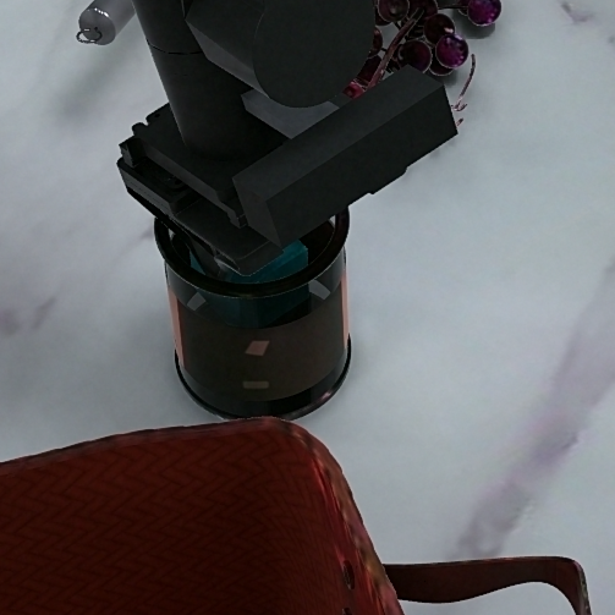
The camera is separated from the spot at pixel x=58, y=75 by 1.49m.
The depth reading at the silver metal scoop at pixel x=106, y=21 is 1.40m.
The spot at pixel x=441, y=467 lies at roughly 1.31m from the camera.
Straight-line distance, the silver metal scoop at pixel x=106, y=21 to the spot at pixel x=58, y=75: 0.09m.
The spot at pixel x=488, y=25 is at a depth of 1.50m.
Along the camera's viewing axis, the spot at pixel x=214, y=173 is 1.18m out.
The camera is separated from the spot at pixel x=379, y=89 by 1.14m.
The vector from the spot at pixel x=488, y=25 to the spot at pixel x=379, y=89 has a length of 0.37m.
